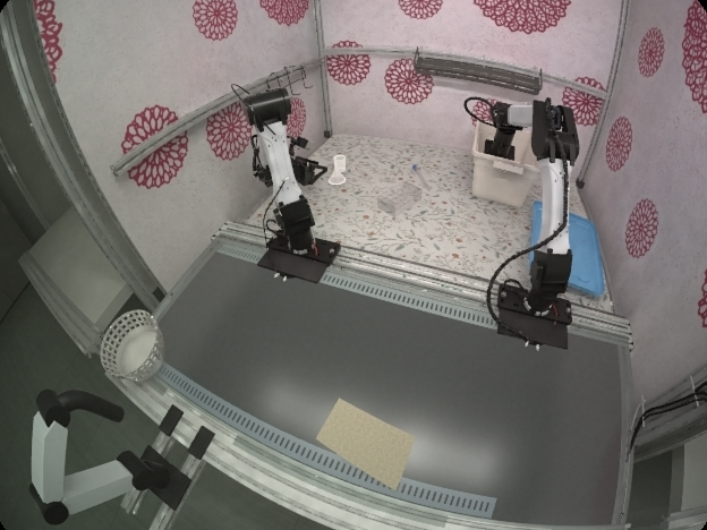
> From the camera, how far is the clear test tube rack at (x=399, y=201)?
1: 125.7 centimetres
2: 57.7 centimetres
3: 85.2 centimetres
3
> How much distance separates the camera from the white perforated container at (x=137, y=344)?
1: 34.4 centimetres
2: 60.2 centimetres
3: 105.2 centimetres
2
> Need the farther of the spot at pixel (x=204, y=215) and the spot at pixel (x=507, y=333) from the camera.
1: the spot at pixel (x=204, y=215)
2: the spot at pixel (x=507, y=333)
1
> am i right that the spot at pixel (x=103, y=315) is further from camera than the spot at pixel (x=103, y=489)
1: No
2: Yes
2
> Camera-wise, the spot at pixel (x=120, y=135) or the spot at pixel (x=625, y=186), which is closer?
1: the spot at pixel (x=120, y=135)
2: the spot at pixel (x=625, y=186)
1
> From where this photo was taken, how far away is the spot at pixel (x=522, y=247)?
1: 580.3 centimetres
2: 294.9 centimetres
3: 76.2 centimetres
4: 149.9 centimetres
3
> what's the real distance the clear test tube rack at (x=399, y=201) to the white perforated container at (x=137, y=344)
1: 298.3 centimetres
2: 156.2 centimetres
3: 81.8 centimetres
3
